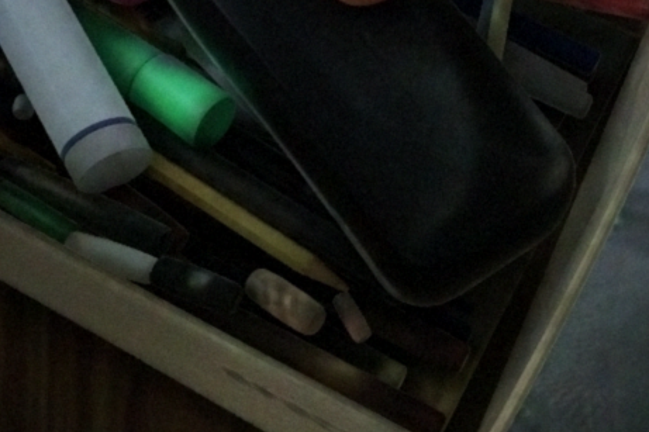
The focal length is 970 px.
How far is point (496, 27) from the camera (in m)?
0.293
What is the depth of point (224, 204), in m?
0.277
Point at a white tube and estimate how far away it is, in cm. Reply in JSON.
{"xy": [107, 131], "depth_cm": 26.2}
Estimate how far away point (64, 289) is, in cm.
24.5
